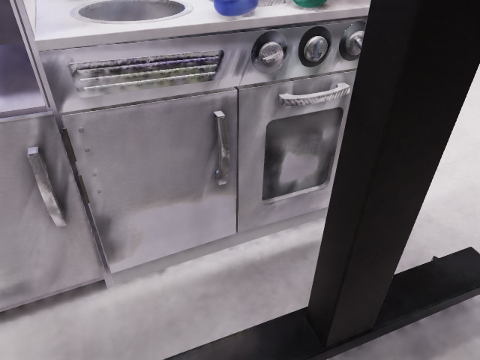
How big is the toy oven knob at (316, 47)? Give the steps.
Physical size ~ 3.8 cm
Edge pixels: (306, 58), (325, 39)
Size in the image = sqrt((325 - 306)**2 + (58 - 39)**2) = 27 px
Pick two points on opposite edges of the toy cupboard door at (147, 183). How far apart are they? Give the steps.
Physical size ~ 23.5 cm
Edge pixels: (84, 193), (236, 170)
Size in the image = sqrt((236 - 84)**2 + (193 - 170)**2) = 154 px
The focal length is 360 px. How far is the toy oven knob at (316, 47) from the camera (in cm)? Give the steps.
Depth = focal length * physical size / size in the image = 360 * 3.8 / 27 = 50.7 cm
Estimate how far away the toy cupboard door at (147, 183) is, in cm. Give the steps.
Depth = focal length * physical size / size in the image = 360 * 23.5 / 154 = 54.9 cm
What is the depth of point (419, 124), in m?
0.300
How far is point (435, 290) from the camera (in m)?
0.558
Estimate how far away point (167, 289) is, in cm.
64.8
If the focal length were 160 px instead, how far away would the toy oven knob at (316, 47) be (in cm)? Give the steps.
Depth = focal length * physical size / size in the image = 160 * 3.8 / 27 = 22.5 cm
